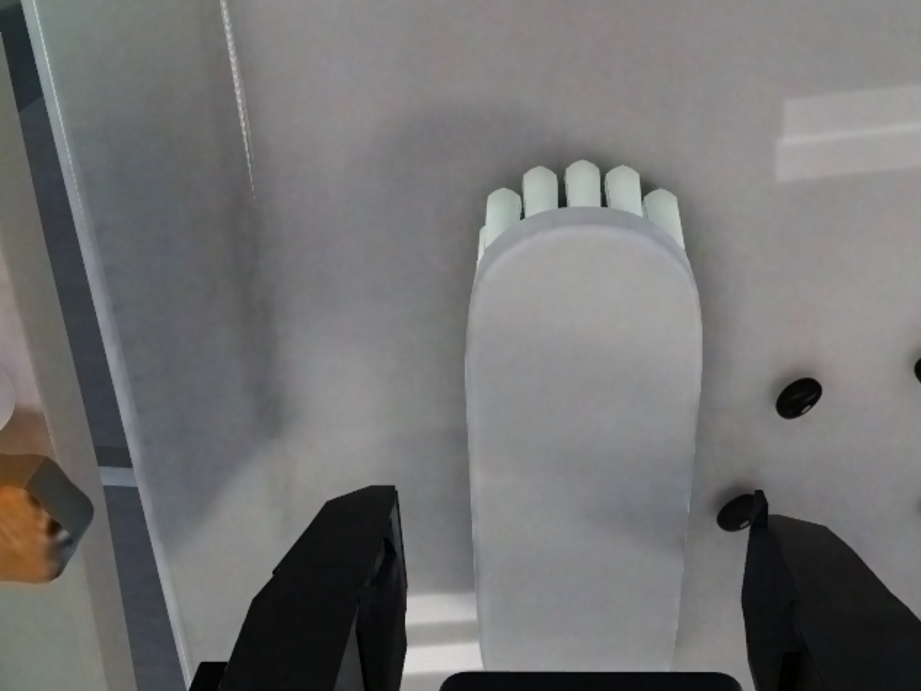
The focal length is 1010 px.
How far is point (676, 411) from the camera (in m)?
0.153
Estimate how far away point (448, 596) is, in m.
0.210
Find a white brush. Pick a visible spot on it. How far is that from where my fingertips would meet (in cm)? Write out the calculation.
Where the fingertips would meet: pixel (578, 558), depth ≈ 15.8 cm
White brush: pixel (593, 484), depth ≈ 16.1 cm
Ahead = object depth - fingertip depth = 16.1 - 15.8 = 0.3 cm
Right of the fingertips ≈ 0.3 cm
Down from the fingertips ≈ -1.1 cm
Total distance = √(ahead² + right² + down²) = √(0.3² + 0.3² + (-1.1)²) = 1.2 cm
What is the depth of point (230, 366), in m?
0.168
